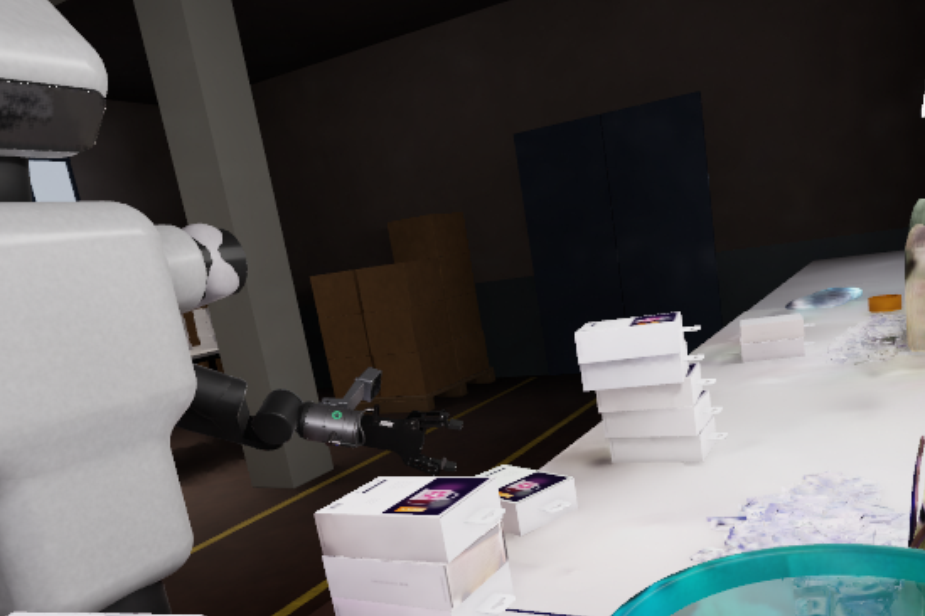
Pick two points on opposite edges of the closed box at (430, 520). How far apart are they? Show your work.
Physical span ≈ 20.3 cm
Opposite edges: (315, 520), (499, 520)
Span in the image = 499 - 315 = 184 px
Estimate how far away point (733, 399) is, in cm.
161.1
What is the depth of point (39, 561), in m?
0.646
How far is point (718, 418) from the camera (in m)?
1.481
